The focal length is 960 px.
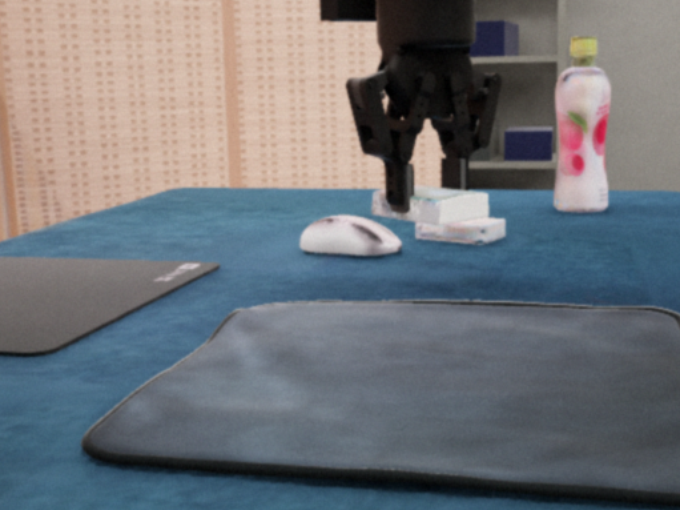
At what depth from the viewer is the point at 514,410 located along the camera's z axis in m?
0.455

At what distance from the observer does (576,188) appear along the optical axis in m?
1.133

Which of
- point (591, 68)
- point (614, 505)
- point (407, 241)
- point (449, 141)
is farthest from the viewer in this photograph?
point (591, 68)

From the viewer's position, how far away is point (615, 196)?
50.29 inches

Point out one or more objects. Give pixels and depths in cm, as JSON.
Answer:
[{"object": "grey cloth", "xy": [357, 374], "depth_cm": 52.1}, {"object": "white computer mouse", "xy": [334, 240], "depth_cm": 89.8}, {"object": "white peach drink bottle", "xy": [590, 195], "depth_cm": 113.1}]

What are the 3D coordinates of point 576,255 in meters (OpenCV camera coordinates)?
(0.217, 0.000, 0.877)

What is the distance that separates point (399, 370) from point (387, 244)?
37.5cm

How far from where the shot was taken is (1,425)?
0.477 meters

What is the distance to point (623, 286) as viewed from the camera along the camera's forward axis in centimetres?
74.3

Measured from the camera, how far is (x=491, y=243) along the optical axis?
949 millimetres

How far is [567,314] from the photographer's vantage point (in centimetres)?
63.6

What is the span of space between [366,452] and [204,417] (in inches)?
3.40

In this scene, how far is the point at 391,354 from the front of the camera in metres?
0.556

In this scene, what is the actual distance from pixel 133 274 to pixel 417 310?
279 mm

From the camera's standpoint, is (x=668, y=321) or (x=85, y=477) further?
(x=668, y=321)

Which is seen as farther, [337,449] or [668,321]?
[668,321]

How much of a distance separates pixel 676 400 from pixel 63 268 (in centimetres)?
56.7

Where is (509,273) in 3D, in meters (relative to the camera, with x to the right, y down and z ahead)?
(0.142, 0.016, 0.803)
